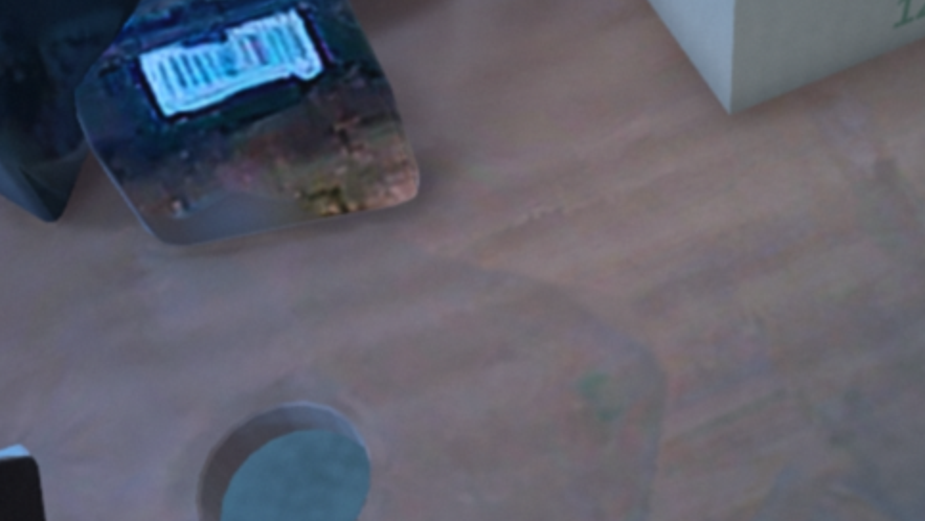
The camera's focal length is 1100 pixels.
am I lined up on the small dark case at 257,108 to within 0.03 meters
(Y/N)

N

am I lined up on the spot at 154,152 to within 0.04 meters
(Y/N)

N

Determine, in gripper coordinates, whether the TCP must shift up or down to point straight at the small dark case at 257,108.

up

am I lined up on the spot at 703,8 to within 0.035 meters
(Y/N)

N

